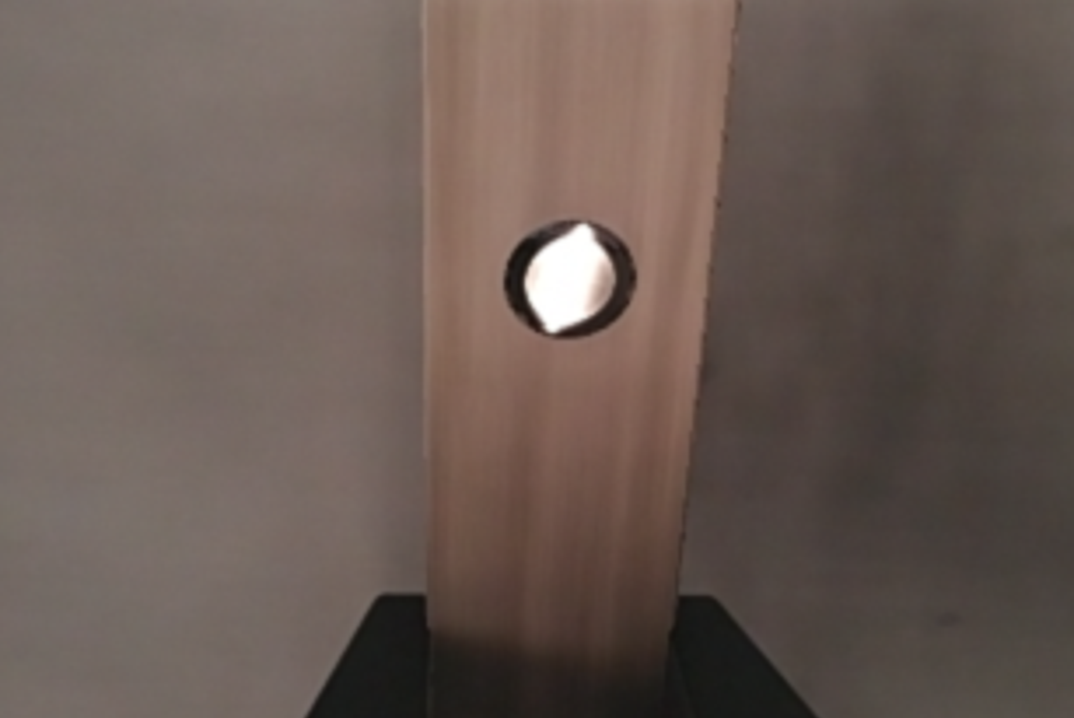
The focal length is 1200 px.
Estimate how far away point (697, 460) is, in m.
0.12
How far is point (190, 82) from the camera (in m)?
0.11
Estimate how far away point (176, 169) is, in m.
0.11
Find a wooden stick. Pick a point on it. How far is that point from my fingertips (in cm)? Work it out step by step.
Where the fingertips would meet: at (521, 642), depth ≈ 9.2 cm
Wooden stick: at (568, 387), depth ≈ 7.5 cm
Ahead = object depth - fingertip depth = 7.5 - 9.2 = -1.7 cm
Right of the fingertips ≈ 0.2 cm
Down from the fingertips ≈ -2.1 cm
Distance = √(ahead² + right² + down²) = √((-1.7)² + 0.2² + (-2.1)²) = 2.7 cm
